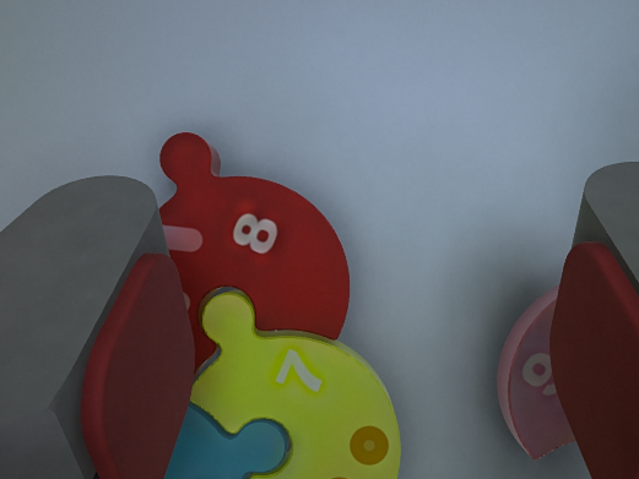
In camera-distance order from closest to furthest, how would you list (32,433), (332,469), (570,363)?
1. (32,433)
2. (570,363)
3. (332,469)

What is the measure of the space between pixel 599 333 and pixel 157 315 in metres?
0.060

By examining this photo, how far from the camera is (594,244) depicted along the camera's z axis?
96mm

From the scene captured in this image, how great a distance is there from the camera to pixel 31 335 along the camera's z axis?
3.36 inches

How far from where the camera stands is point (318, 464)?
15.8 centimetres

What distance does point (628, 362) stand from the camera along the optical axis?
8.6cm

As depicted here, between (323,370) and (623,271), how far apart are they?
81 millimetres

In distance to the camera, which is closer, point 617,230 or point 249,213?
point 617,230

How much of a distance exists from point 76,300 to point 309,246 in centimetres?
7.5

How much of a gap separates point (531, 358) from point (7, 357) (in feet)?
0.365

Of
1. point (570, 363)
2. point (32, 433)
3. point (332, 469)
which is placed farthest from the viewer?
point (332, 469)

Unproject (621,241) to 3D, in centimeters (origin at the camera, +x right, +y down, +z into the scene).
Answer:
(4.0, 0.0, 9.3)

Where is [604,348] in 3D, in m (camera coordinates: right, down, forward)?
(0.038, 0.014, 0.093)

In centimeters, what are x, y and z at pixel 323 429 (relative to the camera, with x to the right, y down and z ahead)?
(0.1, 4.2, 15.8)

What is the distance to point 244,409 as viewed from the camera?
15.8cm

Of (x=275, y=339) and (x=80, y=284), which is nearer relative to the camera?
(x=80, y=284)

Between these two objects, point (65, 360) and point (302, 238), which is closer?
point (65, 360)

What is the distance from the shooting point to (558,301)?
10.9 centimetres

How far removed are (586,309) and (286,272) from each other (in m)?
0.075

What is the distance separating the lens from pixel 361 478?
15.7 cm

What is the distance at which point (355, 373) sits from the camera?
15.8 centimetres

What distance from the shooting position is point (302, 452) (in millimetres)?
158

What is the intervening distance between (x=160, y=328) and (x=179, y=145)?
0.225 ft
